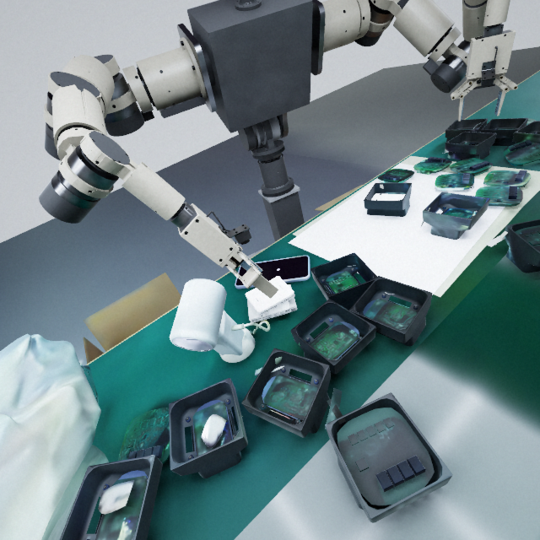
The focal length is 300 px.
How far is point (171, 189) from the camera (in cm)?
41.8
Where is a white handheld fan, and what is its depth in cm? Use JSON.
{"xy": [190, 330], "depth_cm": 37.2}
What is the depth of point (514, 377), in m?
0.376
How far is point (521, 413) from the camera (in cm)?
34.4
